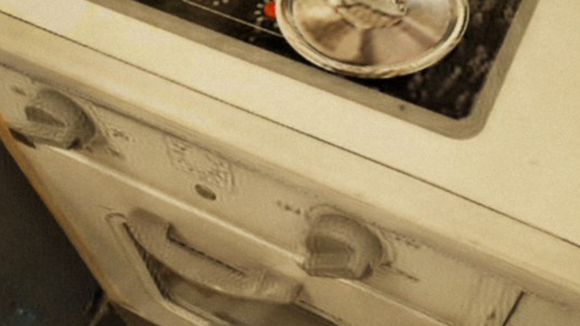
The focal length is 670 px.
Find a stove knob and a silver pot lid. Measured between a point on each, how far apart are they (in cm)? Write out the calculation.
Stove knob: at (48, 122), depth ≈ 38.3 cm
Silver pot lid: at (422, 6), depth ≈ 34.8 cm
Gap in the image plane ≈ 21.7 cm
Depth gap = 38.3 − 34.8 = 3.5 cm
Straight-line distance = √(gap in the image plane² + depth gap²) = √(21.7² + 3.5²) = 22.0 cm
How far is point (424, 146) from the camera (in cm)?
30.4
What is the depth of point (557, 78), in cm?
32.7
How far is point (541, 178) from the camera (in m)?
0.294
